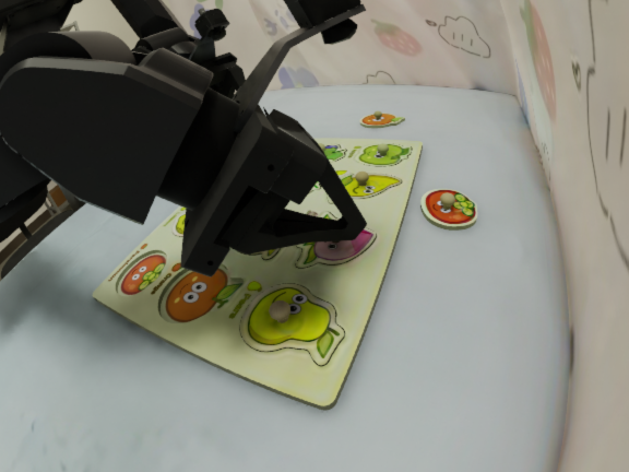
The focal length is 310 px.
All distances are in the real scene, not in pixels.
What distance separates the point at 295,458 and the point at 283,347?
0.059 m

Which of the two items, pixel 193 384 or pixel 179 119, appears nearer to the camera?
pixel 179 119

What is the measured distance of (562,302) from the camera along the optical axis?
0.146 metres

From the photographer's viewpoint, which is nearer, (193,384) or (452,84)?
(193,384)

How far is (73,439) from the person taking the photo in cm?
11.9

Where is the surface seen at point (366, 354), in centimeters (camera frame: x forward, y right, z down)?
(15.2, 2.8, 6.2)

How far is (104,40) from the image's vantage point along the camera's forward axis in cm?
9.2

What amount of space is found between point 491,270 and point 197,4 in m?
0.864

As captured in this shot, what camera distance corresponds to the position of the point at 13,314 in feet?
0.725

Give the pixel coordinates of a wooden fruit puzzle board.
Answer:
[141,286]

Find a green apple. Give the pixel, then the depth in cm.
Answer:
(392, 157), 30.3 cm

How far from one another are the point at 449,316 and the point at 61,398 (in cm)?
26.2

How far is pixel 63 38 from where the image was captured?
6.7 centimetres

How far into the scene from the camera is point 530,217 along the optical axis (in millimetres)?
210

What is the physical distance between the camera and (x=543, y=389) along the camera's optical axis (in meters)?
0.112

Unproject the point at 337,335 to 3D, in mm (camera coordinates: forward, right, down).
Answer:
(156, 13, 52)

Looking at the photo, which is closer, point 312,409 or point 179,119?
point 179,119

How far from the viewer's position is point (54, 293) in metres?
0.237

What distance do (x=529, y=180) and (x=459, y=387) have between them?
0.734ft
